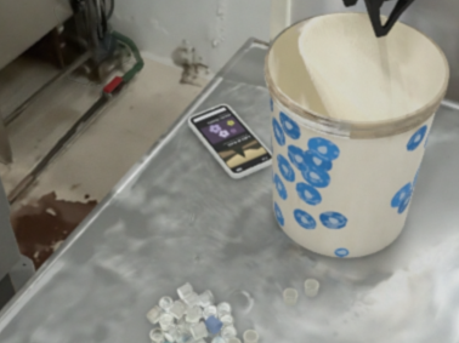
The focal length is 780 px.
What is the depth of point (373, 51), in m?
1.100
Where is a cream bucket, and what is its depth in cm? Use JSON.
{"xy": [326, 98], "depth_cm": 116.8}
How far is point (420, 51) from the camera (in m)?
1.040
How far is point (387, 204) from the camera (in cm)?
103.9
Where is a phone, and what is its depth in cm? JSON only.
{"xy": [219, 130], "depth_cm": 130.8}
